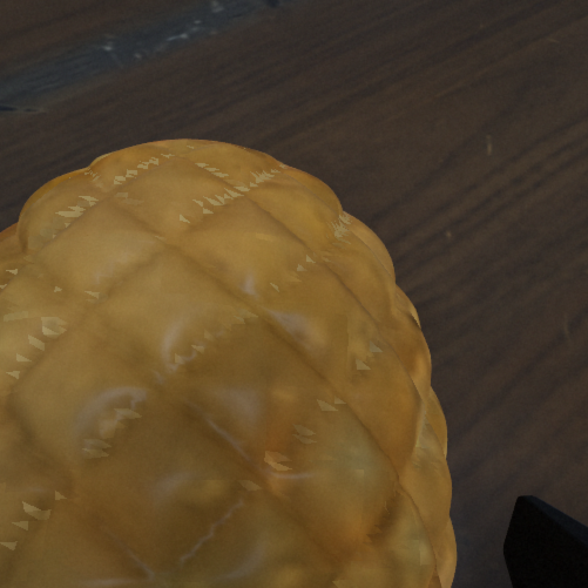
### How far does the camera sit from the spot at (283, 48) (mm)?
Close to 213 mm.

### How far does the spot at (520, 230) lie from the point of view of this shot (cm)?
Depth: 18.4 cm.

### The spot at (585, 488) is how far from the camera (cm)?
Roughly 14.7 cm.

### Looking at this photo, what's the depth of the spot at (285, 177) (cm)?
The spot at (285, 177) sits about 8.8 cm away.

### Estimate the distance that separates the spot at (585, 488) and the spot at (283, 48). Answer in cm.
About 17.5 cm, straight-line.

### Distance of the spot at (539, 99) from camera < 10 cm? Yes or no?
No.

